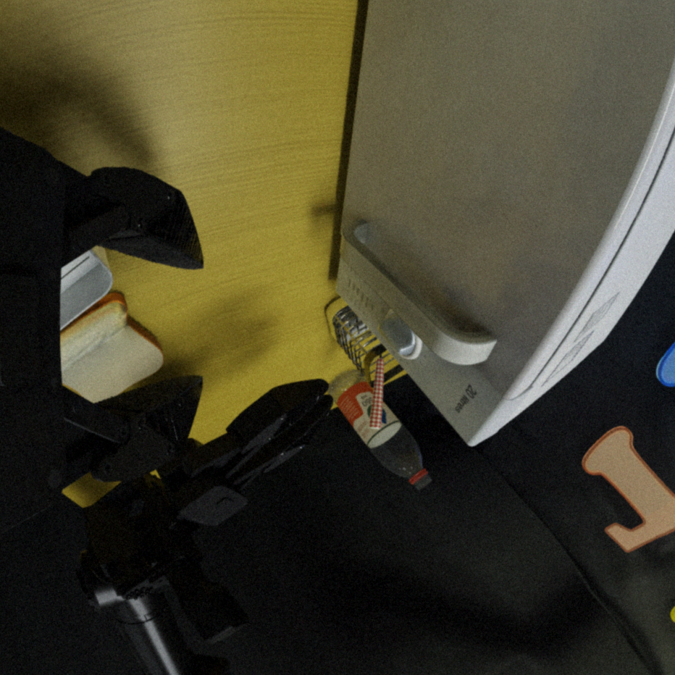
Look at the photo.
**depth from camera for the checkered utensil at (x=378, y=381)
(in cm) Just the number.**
46.0

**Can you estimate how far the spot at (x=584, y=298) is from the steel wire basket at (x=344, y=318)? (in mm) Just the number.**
338

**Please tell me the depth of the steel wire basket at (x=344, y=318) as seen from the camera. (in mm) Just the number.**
501

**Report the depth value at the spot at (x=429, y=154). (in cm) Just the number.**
23.6

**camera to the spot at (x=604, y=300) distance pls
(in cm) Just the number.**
23.0

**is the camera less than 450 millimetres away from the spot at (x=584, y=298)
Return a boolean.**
true

